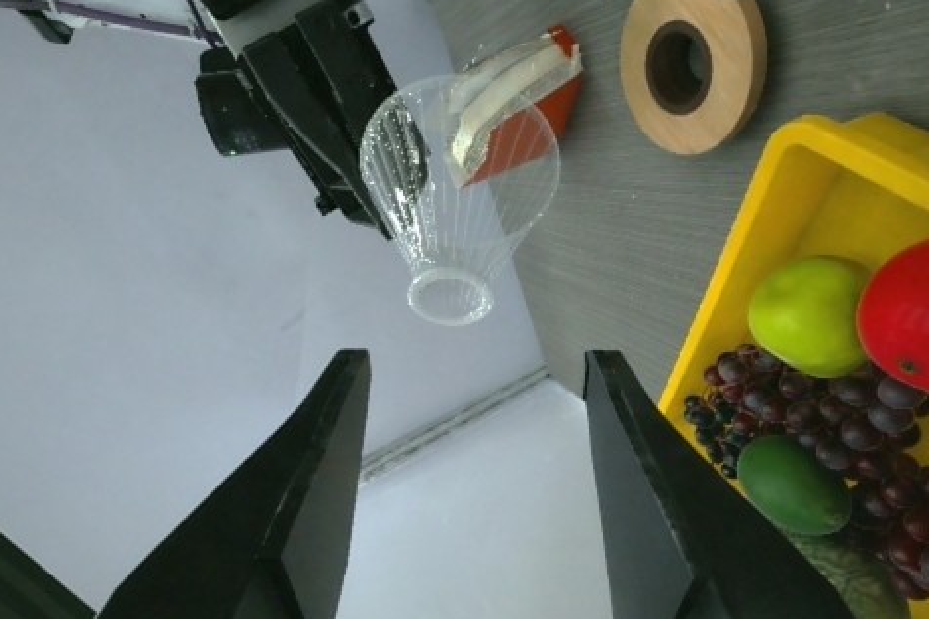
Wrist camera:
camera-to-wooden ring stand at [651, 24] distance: 34 cm.
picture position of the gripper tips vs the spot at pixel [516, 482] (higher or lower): Higher.
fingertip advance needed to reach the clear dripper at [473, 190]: 7 cm.
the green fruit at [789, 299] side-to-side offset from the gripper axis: Right by 20 cm.
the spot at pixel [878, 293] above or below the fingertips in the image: Above.
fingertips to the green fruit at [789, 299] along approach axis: 15 cm.
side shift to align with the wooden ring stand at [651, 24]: Right by 13 cm.
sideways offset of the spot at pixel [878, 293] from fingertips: Right by 20 cm.
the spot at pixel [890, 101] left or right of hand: Right.
